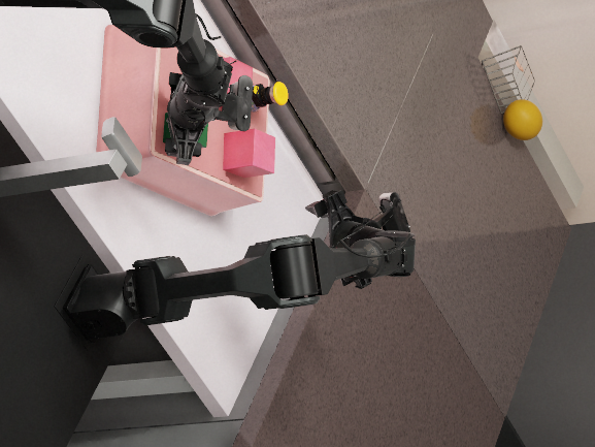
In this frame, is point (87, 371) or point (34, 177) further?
point (87, 371)

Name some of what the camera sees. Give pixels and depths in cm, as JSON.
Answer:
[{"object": "yellow melon", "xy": [521, 117], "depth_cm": 428.3}]

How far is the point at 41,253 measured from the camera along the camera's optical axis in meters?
3.287

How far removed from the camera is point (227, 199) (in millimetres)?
3576

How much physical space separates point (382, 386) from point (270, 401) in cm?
34.2

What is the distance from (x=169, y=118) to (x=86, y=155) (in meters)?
0.262

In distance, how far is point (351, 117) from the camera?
386.2 centimetres

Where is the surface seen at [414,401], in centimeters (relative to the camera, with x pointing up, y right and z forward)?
(-31.3, 20.6, 393.2)

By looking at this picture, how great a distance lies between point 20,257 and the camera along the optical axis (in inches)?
127.78

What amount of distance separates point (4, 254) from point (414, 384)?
0.987 meters

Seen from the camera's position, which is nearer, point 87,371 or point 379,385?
point 87,371

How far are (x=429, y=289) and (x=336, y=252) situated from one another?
921 mm

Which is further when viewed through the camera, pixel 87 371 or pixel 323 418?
pixel 323 418

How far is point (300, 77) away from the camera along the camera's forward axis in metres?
3.741

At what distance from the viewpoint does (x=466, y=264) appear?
163.27 inches

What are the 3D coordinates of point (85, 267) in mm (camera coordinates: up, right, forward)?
(-67, -321, 3361)

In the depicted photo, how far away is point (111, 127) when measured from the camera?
3.036 meters

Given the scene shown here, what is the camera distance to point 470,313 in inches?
162.97
